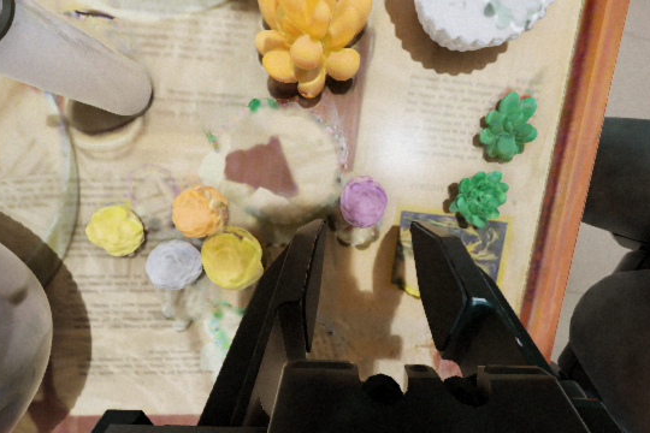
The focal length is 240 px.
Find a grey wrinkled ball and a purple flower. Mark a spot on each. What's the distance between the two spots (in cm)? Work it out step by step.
Grey wrinkled ball: at (172, 260), depth: about 12.1 cm
Purple flower: at (359, 199), depth: about 11.8 cm
Offset in the image plane: about 10.1 cm
Depth offset = 12.1 - 11.8 = 0.3 cm
Distance = sqrt(offset in the image plane^2 + depth offset^2) = sqrt(10.1^2 + 0.3^2) = 10.1 cm
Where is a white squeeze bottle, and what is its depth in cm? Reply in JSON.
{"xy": [48, 46], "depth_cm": 8.1}
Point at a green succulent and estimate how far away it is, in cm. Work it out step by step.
Pixel: (509, 142)
Opposite edges: (493, 109), (527, 143)
Size in pixels = sqrt((527 - 493)^2 + (143 - 109)^2) = 48 px
Physical size: about 2.5 cm
Distance = focal length * physical size / size in pixels = 240 * 2.5 / 48 = 12.5 cm
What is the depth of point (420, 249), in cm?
9.4
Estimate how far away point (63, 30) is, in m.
0.084
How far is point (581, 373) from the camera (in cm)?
19.4
